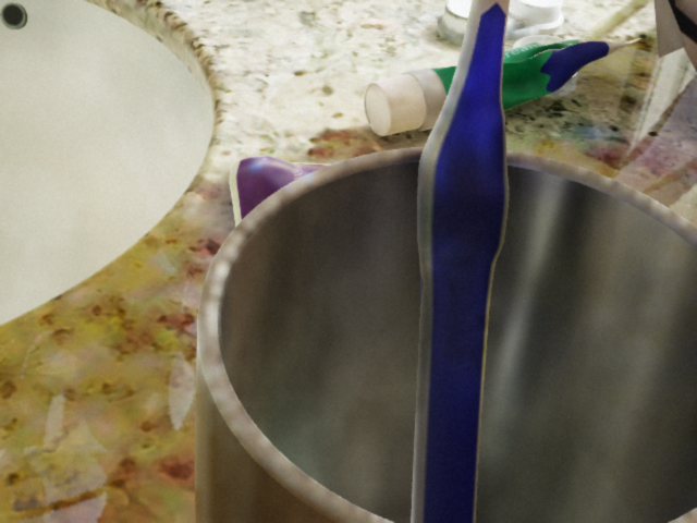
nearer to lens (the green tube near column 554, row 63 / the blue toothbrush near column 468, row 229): the blue toothbrush
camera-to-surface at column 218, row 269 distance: 12 cm
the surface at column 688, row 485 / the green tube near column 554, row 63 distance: 25 cm
